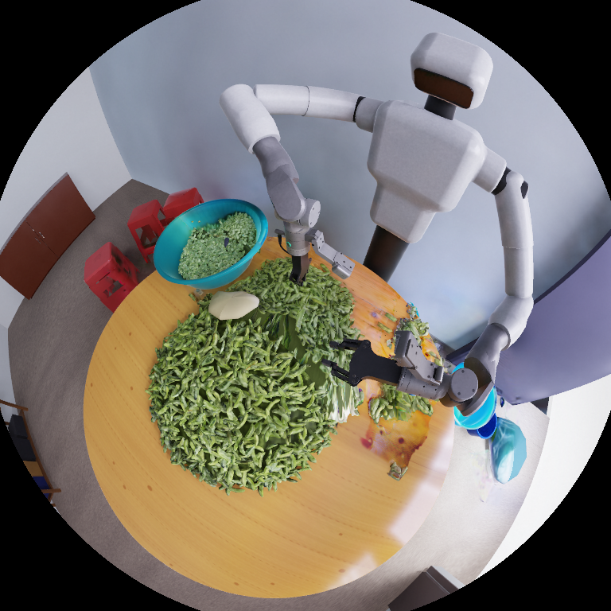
Question: Which would the camera see as farther away: pixel <514, 254> or the teal sack located at <509, 445>?
(a) the teal sack located at <509, 445> (b) pixel <514, 254>
Answer: a

Question: Distance from the teal basin located at <188, 260> to the teal sack located at <509, 445>?
(a) 667 centimetres (b) 464 centimetres (c) 323 centimetres (d) 224 centimetres
Answer: d

Question: How far does the teal basin located at <188, 260> lie from the point of view of this shot?
(a) 117 centimetres (b) 74 centimetres (c) 46 centimetres
Answer: b

